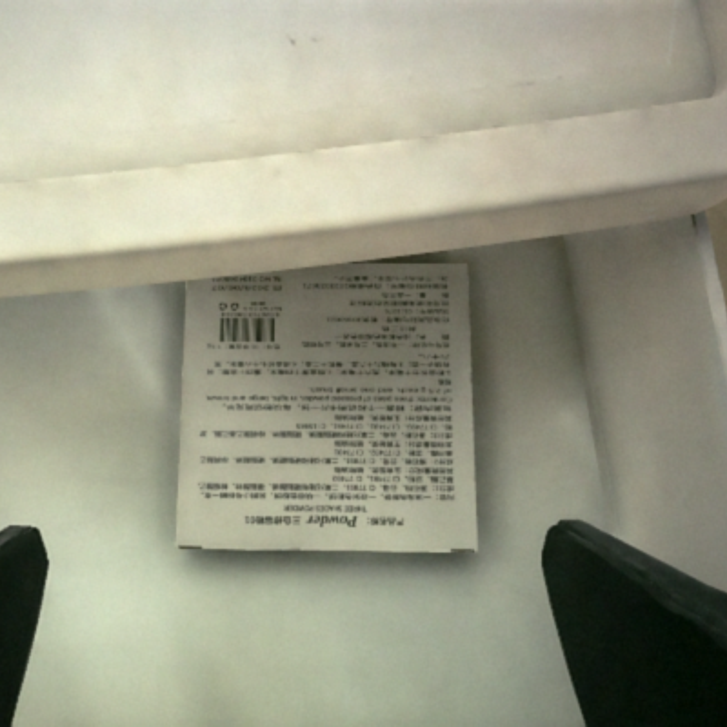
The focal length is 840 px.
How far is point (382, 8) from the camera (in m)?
0.17
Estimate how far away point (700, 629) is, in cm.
9.5
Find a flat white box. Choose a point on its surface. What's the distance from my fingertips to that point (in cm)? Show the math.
Where the fingertips would meet: at (300, 508), depth ≈ 14.2 cm
Flat white box: at (335, 424), depth ≈ 22.0 cm
Ahead = object depth - fingertip depth = 22.0 - 14.2 = 7.8 cm
Right of the fingertips ≈ 1.0 cm
Down from the fingertips ≈ -0.9 cm
Straight-line distance = √(ahead² + right² + down²) = √(7.8² + 1.0² + (-0.9)²) = 7.9 cm
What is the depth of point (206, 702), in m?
0.22
